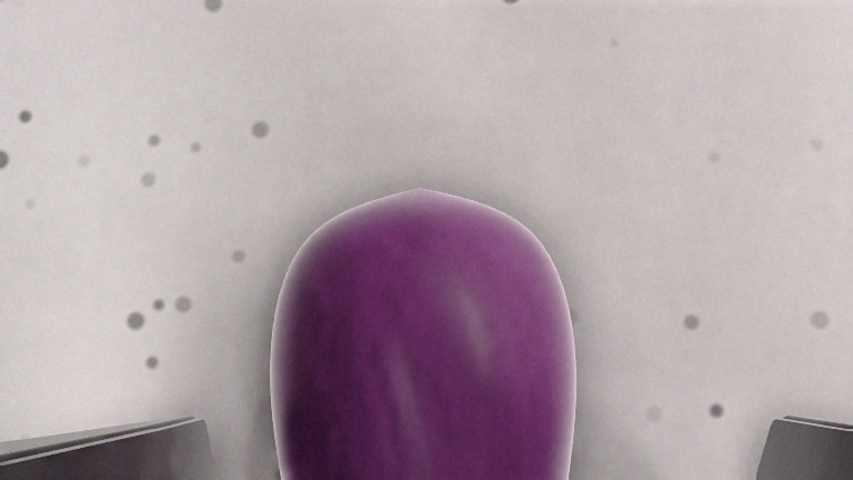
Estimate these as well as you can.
Operator check: the spot at (29,189) left or right of TCP?

left

Want to know: the spot at (431,163) or the spot at (480,18), nearer the gripper tips?

the spot at (431,163)

